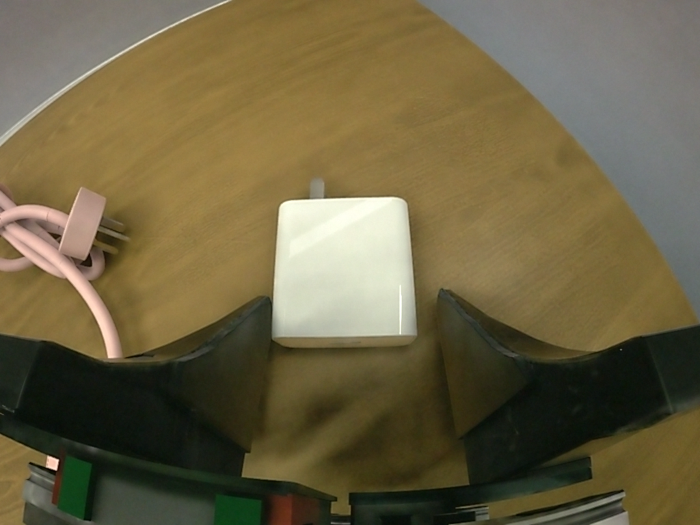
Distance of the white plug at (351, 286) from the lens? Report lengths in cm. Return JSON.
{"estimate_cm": 13.1}

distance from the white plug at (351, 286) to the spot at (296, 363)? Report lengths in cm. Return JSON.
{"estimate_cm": 4.8}

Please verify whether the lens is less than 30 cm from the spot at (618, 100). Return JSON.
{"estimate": true}

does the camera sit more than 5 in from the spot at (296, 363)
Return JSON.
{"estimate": true}

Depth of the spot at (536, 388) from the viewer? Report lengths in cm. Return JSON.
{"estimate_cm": 6.4}

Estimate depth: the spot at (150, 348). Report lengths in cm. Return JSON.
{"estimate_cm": 15.7}

